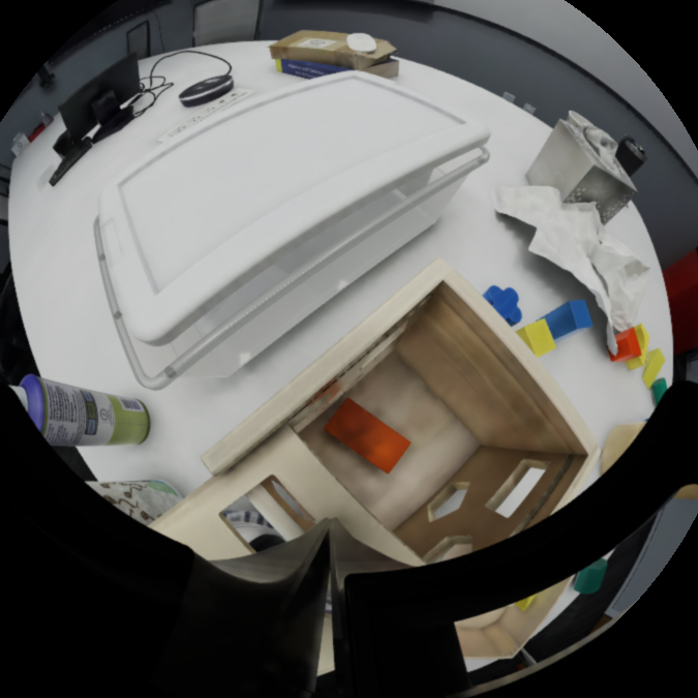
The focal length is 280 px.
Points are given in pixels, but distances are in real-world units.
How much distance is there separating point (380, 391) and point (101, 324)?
0.347 meters

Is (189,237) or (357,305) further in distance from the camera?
(357,305)

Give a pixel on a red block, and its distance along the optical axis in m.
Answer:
(627, 346), 0.225 m

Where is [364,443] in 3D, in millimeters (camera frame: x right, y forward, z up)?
(11, 192, -68)

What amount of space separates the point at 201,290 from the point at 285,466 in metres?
0.092

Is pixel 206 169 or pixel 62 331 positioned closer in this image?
pixel 206 169

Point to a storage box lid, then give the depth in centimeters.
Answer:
(178, 271), 12.9 centimeters

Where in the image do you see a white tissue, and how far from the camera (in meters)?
[570, 242], 0.253 meters

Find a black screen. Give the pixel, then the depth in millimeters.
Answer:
(114, 122), 355 millimeters

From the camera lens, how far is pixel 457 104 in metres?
0.387

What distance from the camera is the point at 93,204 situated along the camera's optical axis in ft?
0.999

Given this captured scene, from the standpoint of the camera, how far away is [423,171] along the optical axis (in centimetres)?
16.0

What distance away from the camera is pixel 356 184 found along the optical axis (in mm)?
143

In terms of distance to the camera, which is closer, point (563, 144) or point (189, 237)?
point (189, 237)

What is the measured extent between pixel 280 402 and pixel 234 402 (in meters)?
0.161

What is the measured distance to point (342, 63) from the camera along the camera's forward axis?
1.123 feet

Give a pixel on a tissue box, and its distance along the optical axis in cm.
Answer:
(552, 168), 25.9 cm

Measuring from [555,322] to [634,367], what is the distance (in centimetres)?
20.1

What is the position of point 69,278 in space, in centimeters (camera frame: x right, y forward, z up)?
(-44.4, 26.6, 10.3)

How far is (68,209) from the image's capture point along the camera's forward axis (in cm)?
30.6

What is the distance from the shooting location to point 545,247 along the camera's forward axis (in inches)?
9.29

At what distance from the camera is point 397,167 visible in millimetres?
149
